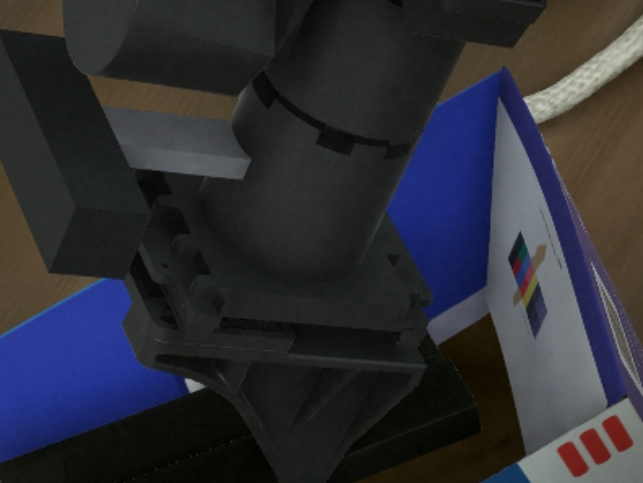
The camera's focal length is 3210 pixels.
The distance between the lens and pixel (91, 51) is 945 mm.
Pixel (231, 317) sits 1007 mm from the camera.
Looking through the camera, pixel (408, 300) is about 1022 mm away.
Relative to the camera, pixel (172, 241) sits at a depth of 1008 mm.
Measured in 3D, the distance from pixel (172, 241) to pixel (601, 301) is 181 mm.
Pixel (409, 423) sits 1096 mm from the camera.
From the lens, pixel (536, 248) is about 1154 mm away.
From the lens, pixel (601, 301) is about 1115 mm away.
